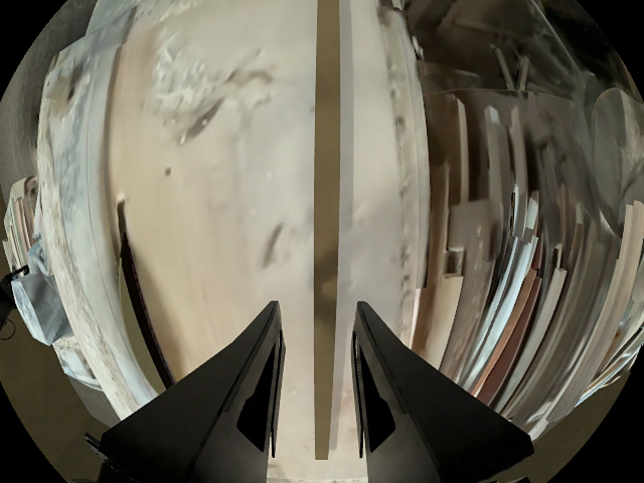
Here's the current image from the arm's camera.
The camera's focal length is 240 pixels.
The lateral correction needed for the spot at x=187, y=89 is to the left.
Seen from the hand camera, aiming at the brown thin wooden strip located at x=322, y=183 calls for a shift up.
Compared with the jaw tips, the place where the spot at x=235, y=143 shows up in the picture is higher.
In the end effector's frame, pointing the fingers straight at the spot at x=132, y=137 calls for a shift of 109 mm to the left and 77 mm up.
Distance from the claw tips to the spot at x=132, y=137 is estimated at 144 mm.
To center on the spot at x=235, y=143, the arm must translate left.
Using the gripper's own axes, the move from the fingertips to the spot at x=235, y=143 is 39 mm to the left, 63 mm up and 47 mm forward.
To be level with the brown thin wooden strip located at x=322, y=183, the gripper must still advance 30 mm.
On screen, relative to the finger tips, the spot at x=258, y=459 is lower.
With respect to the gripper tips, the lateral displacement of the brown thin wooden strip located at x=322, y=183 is 3 mm to the right.
